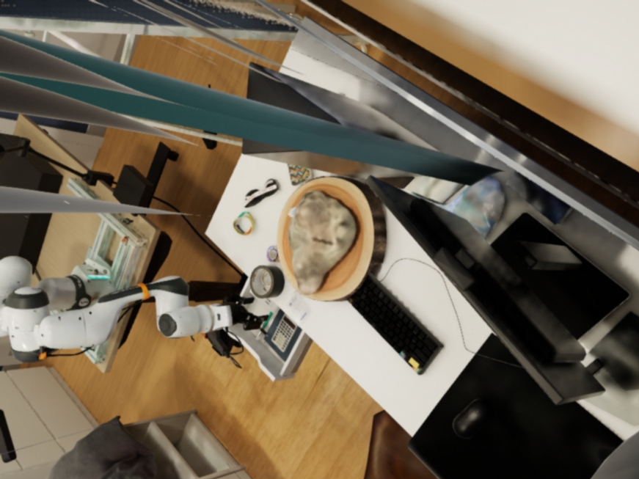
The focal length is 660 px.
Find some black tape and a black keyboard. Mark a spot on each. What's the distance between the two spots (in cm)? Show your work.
Black tape: pixel (274, 270), depth ≈ 195.8 cm
Black keyboard: pixel (368, 305), depth ≈ 177.0 cm
Gap in the image plane ≈ 29.5 cm
Depth gap = 195.8 - 177.0 = 18.8 cm
Straight-line distance = √(gap in the image plane² + depth gap²) = √(29.5² + 18.8²) = 35.0 cm
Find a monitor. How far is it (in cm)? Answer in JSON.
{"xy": [516, 298], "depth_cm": 121.7}
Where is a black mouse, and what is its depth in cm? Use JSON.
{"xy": [481, 417], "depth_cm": 157.7}
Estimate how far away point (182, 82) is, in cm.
70.3
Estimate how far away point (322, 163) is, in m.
1.547
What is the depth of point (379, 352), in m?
1.782
